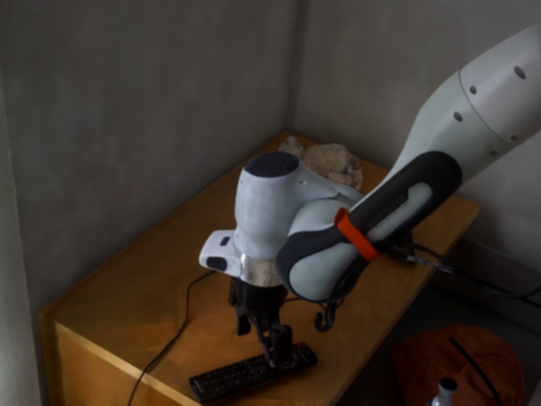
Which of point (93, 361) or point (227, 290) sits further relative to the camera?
point (227, 290)

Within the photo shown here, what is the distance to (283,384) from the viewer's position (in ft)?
4.038

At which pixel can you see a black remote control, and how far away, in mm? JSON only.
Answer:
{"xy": [224, 377], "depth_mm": 1194}

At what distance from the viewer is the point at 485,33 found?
1.580 meters

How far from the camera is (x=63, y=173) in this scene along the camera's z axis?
125.6 cm

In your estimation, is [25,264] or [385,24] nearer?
[25,264]

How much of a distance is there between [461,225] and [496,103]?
82.4 cm

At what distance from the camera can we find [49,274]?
4.320 feet

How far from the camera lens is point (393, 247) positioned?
1492 mm

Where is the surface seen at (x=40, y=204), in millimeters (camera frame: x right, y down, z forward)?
(-363, 2, 1231)

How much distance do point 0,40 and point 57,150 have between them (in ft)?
0.750

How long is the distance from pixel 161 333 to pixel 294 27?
842 millimetres

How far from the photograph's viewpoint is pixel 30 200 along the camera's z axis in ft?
3.961

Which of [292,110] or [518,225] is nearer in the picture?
[518,225]

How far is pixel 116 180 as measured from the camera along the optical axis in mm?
1393

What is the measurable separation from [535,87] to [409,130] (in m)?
0.963

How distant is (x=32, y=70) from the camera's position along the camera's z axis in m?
1.112

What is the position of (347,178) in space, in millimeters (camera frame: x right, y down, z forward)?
(165, -53, 1672)
